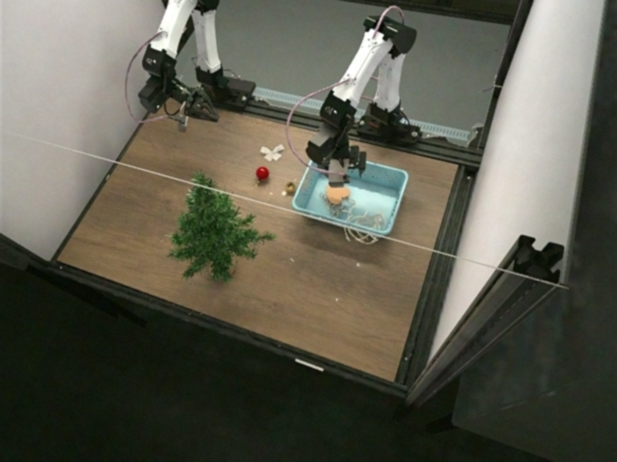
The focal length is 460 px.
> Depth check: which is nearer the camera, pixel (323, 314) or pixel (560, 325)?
Closer: pixel (560, 325)
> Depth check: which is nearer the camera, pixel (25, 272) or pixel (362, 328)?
Closer: pixel (362, 328)
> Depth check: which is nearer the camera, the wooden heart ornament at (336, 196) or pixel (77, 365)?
Closer: the wooden heart ornament at (336, 196)
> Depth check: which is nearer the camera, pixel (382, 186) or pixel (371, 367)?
Closer: pixel (371, 367)
